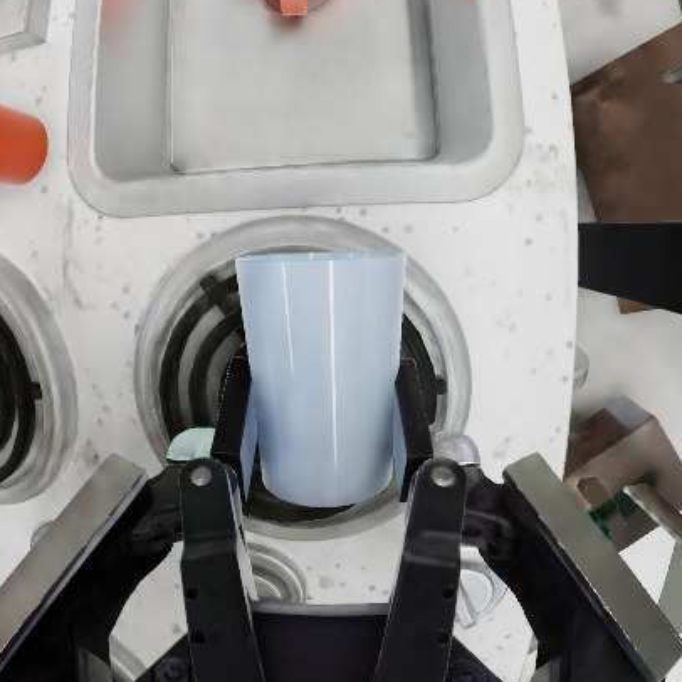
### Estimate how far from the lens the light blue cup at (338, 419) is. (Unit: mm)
124 mm.

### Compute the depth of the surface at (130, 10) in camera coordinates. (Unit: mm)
185 mm.

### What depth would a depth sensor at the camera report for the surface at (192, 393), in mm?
180 mm.

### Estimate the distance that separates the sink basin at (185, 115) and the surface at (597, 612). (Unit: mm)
266 mm.

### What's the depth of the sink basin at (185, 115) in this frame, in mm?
237 mm.

